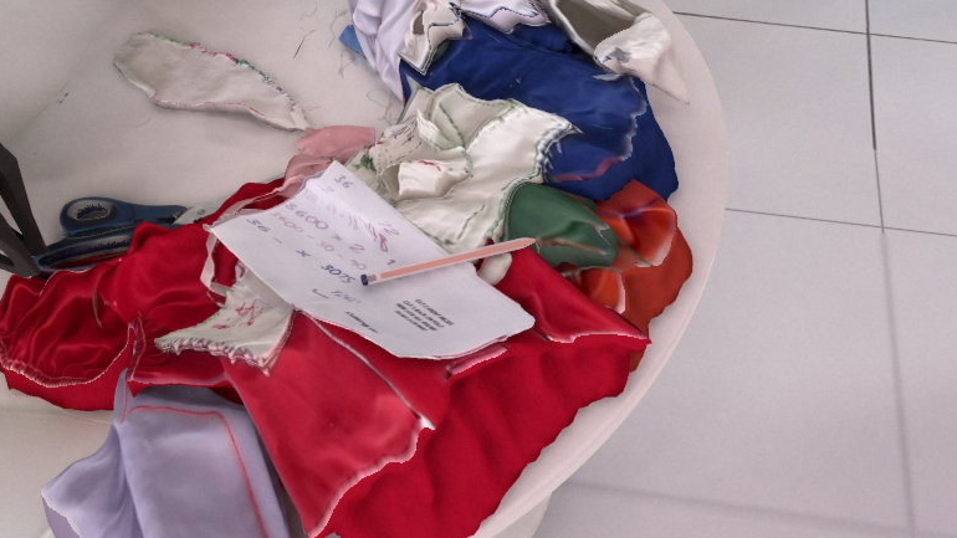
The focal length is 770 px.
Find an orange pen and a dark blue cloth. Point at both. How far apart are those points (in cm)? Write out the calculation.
Orange pen: at (430, 262), depth ≈ 52.0 cm
Dark blue cloth: at (563, 88), depth ≈ 61.2 cm
Gap across the image ≈ 17.5 cm
Depth gap = 61.2 − 52.0 = 9.2 cm
Distance = √(gap across the image² + depth gap²) = √(17.5² + 9.2²) = 19.8 cm
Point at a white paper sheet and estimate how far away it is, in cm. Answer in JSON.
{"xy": [435, 303], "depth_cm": 50.9}
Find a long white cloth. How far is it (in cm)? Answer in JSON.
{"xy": [230, 85], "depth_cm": 74.9}
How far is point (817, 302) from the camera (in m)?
1.435
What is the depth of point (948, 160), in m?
1.667
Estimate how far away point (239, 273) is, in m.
0.544
